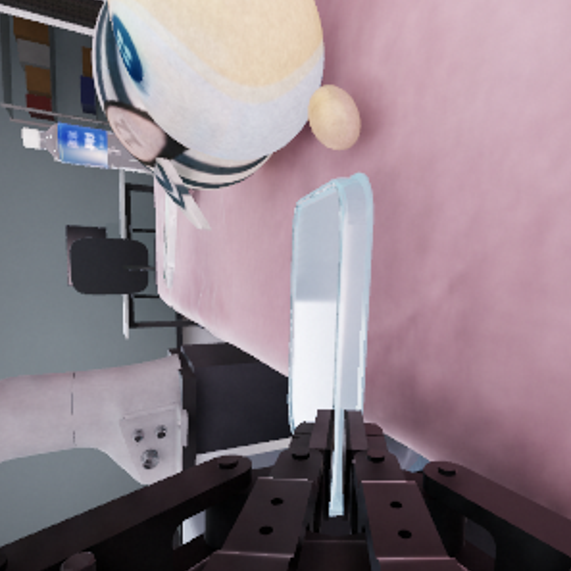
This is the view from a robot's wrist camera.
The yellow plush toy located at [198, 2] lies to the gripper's left.
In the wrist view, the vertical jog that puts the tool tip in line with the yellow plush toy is 0.161 m up.
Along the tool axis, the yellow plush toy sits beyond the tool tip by 0.024 m.
